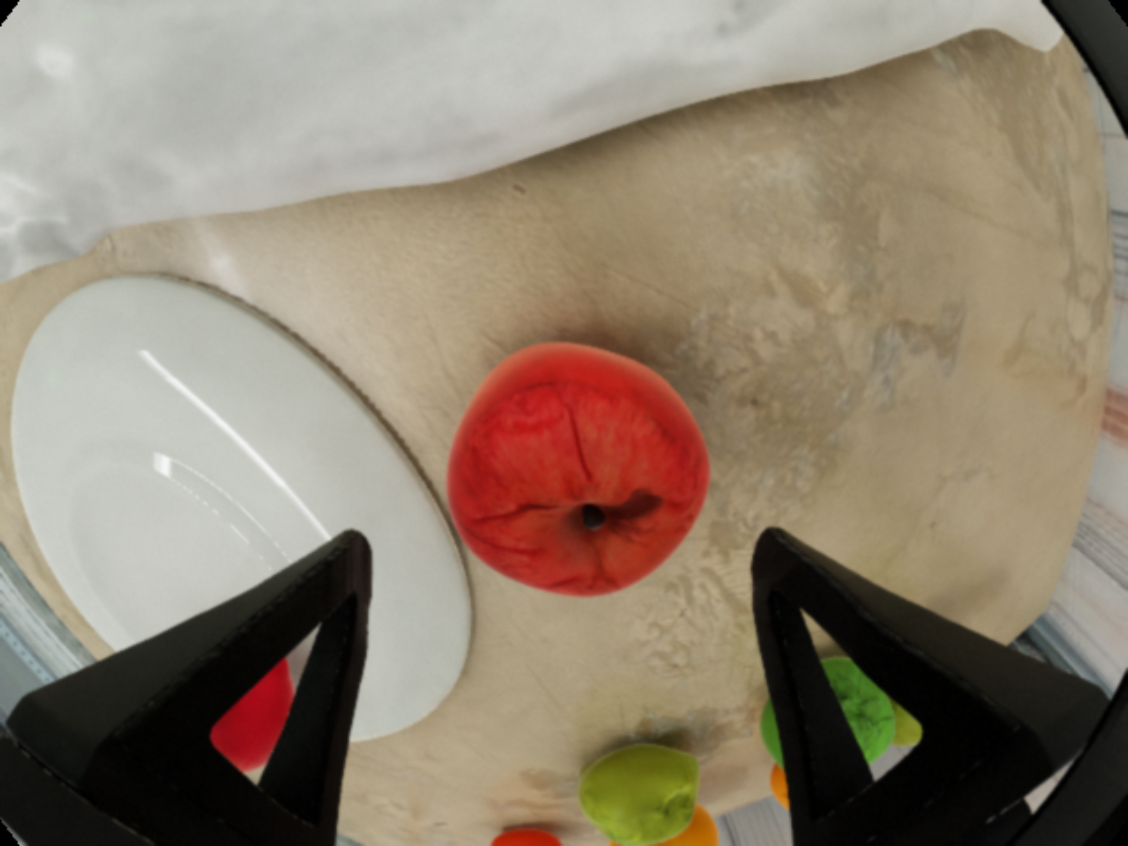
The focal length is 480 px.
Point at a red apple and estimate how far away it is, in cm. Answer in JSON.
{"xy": [578, 487], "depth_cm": 8.6}
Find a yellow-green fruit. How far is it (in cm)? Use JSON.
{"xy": [619, 794], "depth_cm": 18.5}
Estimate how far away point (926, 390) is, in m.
0.15
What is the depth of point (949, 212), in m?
0.12
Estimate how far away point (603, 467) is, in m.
0.09
